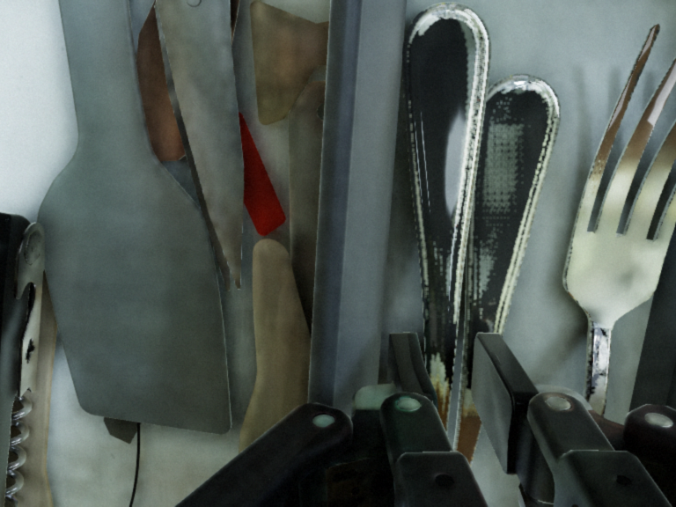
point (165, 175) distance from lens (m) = 0.17
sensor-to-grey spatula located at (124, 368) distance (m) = 0.18
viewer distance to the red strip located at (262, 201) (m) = 0.17
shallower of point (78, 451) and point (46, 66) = point (46, 66)
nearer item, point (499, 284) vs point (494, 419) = point (494, 419)
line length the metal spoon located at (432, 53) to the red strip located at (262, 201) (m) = 0.07
